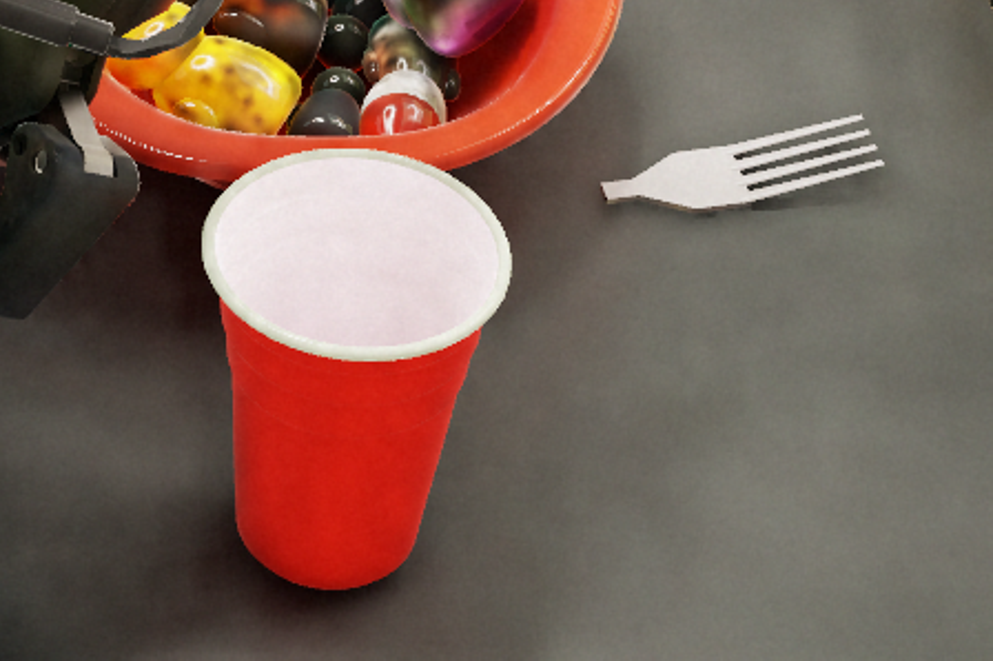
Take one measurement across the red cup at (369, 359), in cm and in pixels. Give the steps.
Actual span ≈ 11.0 cm
Edges: (342, 149), (397, 567)
Span in the image = √((397 - 342)² + (567 - 149)²) = 422 px
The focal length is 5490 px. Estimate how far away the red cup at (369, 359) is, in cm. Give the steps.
Distance from the camera = focal length × actual span / span in the image = 5490 × 11.0 / 422 = 143.1 cm
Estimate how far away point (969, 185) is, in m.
1.544
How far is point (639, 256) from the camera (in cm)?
151.7
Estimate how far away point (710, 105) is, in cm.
156.3
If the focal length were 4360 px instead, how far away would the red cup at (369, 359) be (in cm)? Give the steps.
Distance from the camera = focal length × actual span / span in the image = 4360 × 11.0 / 422 = 113.6 cm
